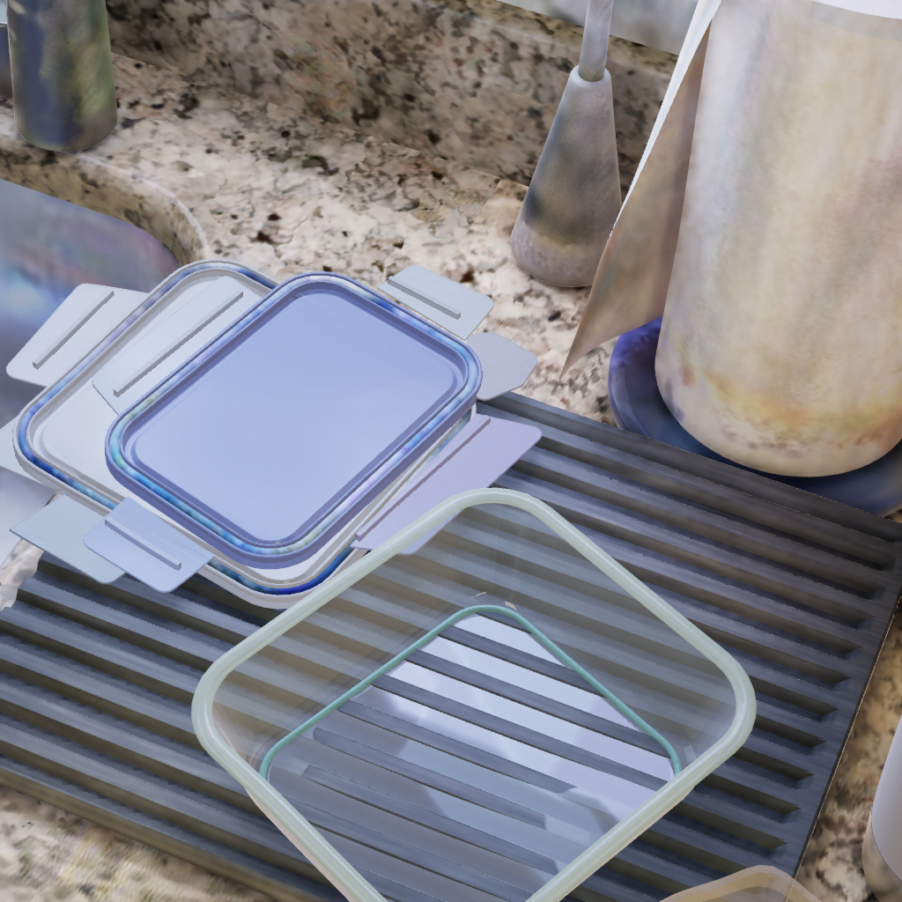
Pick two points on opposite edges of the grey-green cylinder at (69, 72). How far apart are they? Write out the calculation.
Real size ~ 5.8 cm
Edge pixels: (11, 77), (112, 70)
Apparent size = sqrt((112 - 11)**2 + (77 - 70)**2) = 101 px
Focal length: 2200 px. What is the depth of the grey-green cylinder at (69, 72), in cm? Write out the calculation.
Depth = focal length * real size / apparent size = 2200 * 5.8 / 101 = 126.3 cm
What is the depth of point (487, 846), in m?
0.964
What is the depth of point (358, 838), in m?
0.965
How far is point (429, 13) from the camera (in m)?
1.228
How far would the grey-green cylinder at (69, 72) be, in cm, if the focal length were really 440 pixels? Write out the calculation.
Depth = focal length * real size / apparent size = 440 * 5.8 / 101 = 25.3 cm
